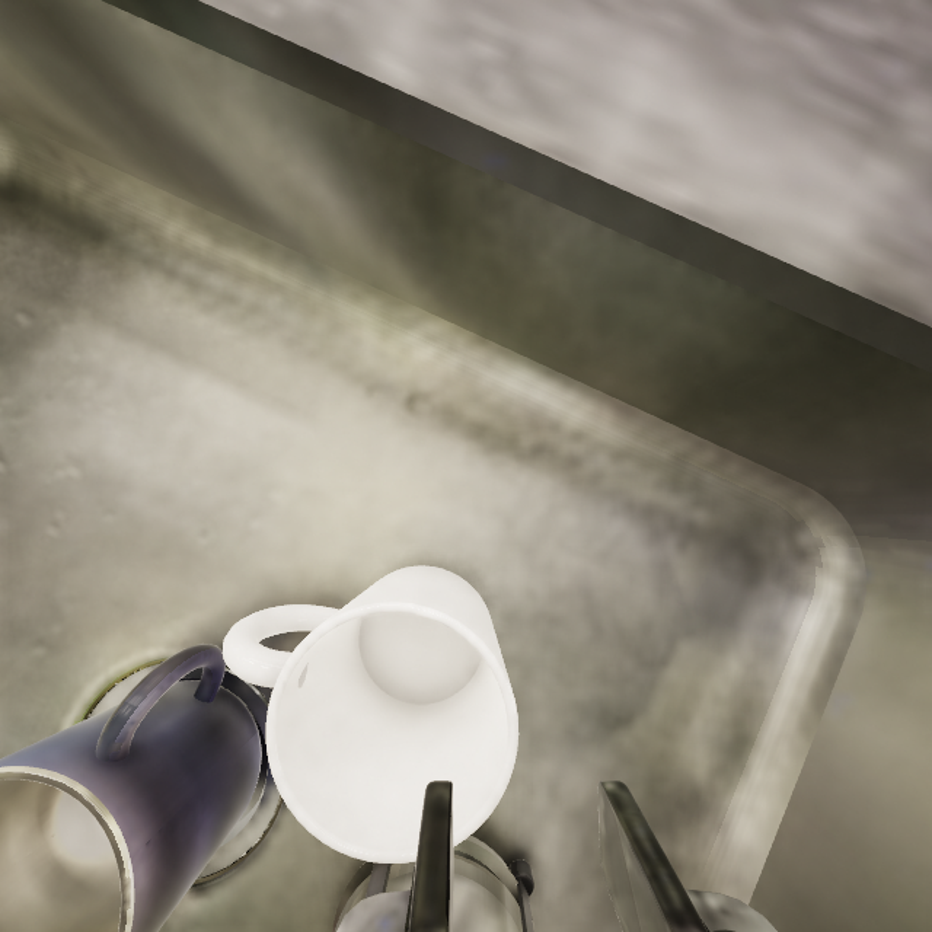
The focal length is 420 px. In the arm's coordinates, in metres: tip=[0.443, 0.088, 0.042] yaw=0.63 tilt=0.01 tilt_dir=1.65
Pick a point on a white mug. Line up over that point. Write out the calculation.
White mug: at (334, 711)
Spot straight below the gripper: (512, 744)
Error right in the image: about -0.069 m
Error up in the image: about -0.012 m (measured in the arm's xy plane; from this camera angle, the point appears above the landing spot)
Image right, in the arm's axes = (cos(yaw), sin(yaw)) = (cos(0.63), sin(0.63)) = (0.808, 0.589)
Image up, in the arm's axes = (-sin(yaw), cos(yaw)) = (-0.589, 0.808)
Move = error right * image right + error up * image up = -0.069 * (0.808, 0.589) + (-0.012) * (-0.589, 0.808) = (-0.049, -0.050) m
Goal = tip + move = (0.443, 0.088) + (-0.049, -0.050) = (0.394, 0.038) m
Distance to move = sqrt((-0.049)^2 + (-0.050)^2) = 0.070 m
Lined up before moving (within 0.02 m)? 0.070 >= 0.02, so no
